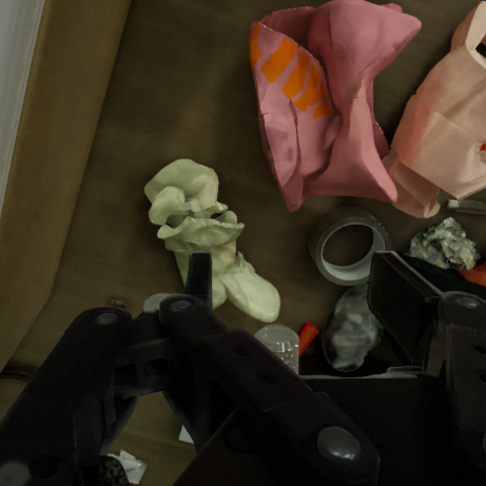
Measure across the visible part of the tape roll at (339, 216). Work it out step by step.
Actual size ≈ 9.8 cm
Edge pixels: (323, 277), (370, 213)
Size in pixels = √((370 - 323)² + (277 - 213)²) = 79 px
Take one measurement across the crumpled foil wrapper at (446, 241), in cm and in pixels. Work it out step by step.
Actual size ≈ 8.2 cm
Edge pixels: (418, 233), (476, 250)
Size in pixels = √((476 - 418)² + (250 - 233)²) = 60 px
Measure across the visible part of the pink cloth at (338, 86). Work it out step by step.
Actual size ≈ 19.0 cm
Edge pixels: (331, 1), (348, 195)
Size in pixels = √((348 - 331)² + (195 - 1)²) = 195 px
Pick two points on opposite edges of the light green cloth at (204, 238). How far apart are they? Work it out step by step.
Actual size ≈ 19.8 cm
Edge pixels: (166, 166), (244, 313)
Size in pixels = √((244 - 166)² + (313 - 166)²) = 166 px
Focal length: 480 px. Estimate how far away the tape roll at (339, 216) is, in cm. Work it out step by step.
Distance = focal length × actual size / size in pixels = 480 × 9.8 / 79 = 59.5 cm
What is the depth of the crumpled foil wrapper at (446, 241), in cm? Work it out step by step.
Distance = focal length × actual size / size in pixels = 480 × 8.2 / 60 = 65.6 cm
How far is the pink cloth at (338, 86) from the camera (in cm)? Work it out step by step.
Distance = focal length × actual size / size in pixels = 480 × 19.0 / 195 = 46.8 cm
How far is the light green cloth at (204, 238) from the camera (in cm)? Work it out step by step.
Distance = focal length × actual size / size in pixels = 480 × 19.8 / 166 = 57.3 cm
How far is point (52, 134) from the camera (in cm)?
39.1
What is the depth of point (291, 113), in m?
0.49
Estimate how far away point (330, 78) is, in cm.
47.1
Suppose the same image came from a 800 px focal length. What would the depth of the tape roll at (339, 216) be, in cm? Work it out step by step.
Distance = focal length × actual size / size in pixels = 800 × 9.8 / 79 = 99.2 cm
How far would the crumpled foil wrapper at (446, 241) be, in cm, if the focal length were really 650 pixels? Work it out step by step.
Distance = focal length × actual size / size in pixels = 650 × 8.2 / 60 = 88.8 cm
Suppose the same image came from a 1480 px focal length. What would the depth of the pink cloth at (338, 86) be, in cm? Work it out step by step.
Distance = focal length × actual size / size in pixels = 1480 × 19.0 / 195 = 144.2 cm
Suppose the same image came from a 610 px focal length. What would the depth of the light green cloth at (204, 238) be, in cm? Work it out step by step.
Distance = focal length × actual size / size in pixels = 610 × 19.8 / 166 = 72.8 cm
